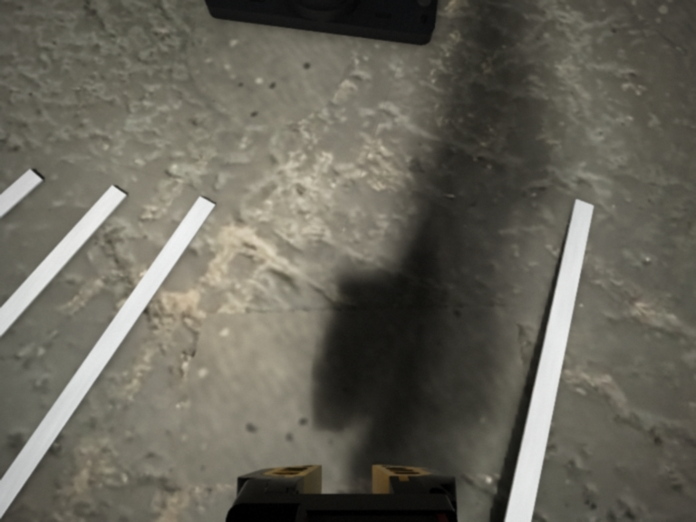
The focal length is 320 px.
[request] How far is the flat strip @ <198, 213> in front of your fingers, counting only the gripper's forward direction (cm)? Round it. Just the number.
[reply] 4
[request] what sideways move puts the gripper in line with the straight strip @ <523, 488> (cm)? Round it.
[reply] right 10
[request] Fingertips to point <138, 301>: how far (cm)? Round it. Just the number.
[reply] 18
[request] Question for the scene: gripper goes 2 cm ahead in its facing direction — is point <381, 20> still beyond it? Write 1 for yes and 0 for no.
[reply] 1
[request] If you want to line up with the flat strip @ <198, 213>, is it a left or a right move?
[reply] left
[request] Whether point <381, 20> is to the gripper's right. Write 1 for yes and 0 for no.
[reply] 1
